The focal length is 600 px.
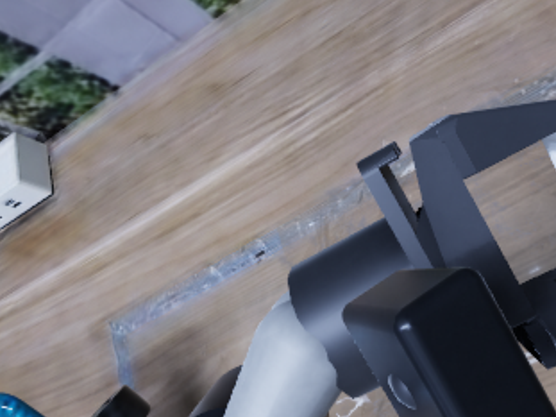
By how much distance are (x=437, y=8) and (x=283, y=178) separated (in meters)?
0.207

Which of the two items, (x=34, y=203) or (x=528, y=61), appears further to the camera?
(x=34, y=203)

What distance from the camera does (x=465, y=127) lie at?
0.592 ft

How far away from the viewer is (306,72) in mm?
590

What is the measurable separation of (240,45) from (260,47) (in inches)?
1.06

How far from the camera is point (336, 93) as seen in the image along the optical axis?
1.846 feet

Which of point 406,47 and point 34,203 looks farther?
point 34,203

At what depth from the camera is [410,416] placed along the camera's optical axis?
14.0 cm

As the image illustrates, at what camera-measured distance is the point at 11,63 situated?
680mm

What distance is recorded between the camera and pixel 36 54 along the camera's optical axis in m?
0.676

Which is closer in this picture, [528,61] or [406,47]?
[528,61]

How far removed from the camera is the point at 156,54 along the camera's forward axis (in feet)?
2.344

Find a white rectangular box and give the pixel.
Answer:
(22, 163)

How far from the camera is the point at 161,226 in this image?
2.122 feet

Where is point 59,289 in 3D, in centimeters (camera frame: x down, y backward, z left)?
(9.1, -71.1, 23.7)

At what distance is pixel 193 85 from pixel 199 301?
0.777 feet

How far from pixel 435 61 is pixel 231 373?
14.03 inches

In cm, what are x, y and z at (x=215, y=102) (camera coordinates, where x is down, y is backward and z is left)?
(-10.9, -64.9, 6.1)
